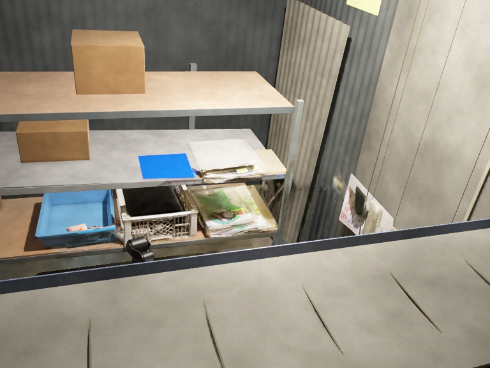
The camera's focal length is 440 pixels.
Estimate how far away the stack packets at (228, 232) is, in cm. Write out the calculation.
Real span ≈ 24.2 cm
Edge pixels: (209, 236), (259, 227)
Span in the image = √((259 - 209)² + (236 - 227)²) = 51 px
Depth = focal length · real span / span in the image = 440 · 24.2 / 51 = 208.8 cm
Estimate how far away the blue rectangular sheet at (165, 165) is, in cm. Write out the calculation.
Real span ≈ 22.2 cm
Edge pixels: (140, 167), (190, 165)
Span in the image = √((190 - 140)² + (167 - 165)²) = 50 px
Depth = focal length · real span / span in the image = 440 · 22.2 / 50 = 195.4 cm
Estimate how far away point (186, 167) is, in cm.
197.8
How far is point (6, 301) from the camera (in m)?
0.871
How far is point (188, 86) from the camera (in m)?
2.001
